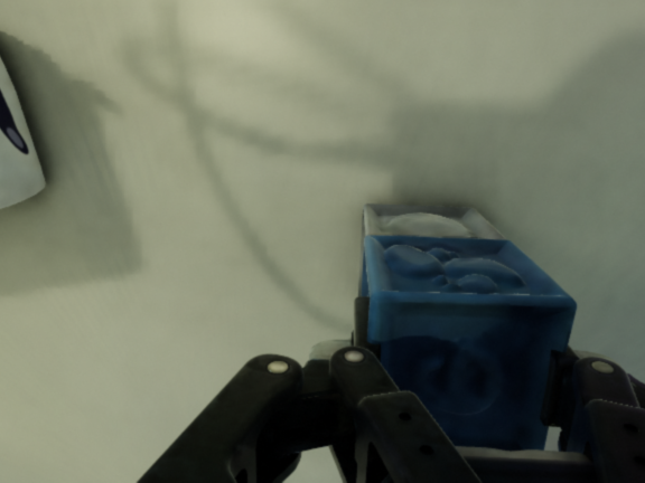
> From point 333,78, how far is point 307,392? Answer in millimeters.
153 mm.
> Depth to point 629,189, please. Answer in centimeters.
22.9 cm.
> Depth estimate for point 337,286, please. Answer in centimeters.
25.2 cm.
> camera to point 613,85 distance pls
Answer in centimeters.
21.5 cm.
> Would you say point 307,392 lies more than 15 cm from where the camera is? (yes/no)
No.
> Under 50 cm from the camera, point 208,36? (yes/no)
Yes.
